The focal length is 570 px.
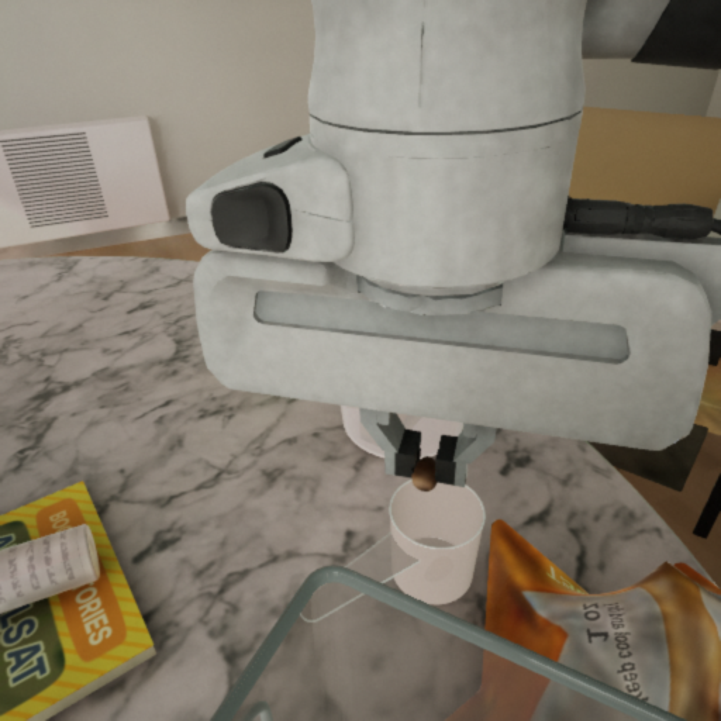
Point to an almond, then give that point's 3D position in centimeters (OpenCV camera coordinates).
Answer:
(421, 469), at (2.9, 5.2, 27.1)

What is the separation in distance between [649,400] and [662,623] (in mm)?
77

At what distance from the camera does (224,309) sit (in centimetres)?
23.2

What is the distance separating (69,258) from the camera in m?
0.66

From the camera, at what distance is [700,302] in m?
0.18

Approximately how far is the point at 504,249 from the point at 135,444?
0.31 m

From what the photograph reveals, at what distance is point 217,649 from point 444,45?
0.27 m

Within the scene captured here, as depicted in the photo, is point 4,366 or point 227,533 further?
point 4,366

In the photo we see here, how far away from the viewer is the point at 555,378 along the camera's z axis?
8.32 inches

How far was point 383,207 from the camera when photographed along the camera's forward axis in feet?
0.55

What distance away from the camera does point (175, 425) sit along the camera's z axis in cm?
40.6

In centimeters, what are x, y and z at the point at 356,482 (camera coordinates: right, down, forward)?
(-0.2, 7.7, 35.8)

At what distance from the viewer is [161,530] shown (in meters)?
0.33

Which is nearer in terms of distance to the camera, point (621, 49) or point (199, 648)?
point (621, 49)

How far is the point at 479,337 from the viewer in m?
0.21

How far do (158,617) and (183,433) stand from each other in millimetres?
141

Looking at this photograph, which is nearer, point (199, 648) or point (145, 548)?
point (199, 648)

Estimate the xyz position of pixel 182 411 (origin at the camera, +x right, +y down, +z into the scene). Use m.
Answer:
(-0.131, 0.038, 0.419)

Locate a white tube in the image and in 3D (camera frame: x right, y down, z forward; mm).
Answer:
(51, 554), at (-148, 92, 271)
